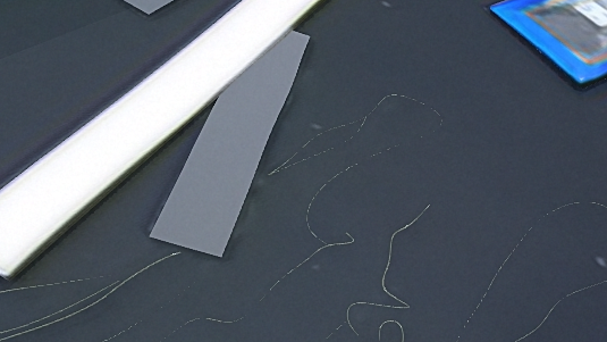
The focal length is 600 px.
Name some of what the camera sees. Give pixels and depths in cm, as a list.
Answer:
- blue packet (599, 22): 47.6 cm
- white strip (148, 105): 39.8 cm
- flat grey strip (201, 180): 36.0 cm

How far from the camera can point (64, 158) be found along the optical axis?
0.36 m

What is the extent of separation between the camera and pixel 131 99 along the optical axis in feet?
1.32

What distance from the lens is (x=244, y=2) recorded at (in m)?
0.48

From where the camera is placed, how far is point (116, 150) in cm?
36.9

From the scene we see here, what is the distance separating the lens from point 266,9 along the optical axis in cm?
47.4

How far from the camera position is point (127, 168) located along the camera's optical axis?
35.9 cm

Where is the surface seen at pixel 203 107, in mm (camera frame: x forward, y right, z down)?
(398, -66, -38)

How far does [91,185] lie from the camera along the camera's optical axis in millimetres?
349

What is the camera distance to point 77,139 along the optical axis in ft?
1.23
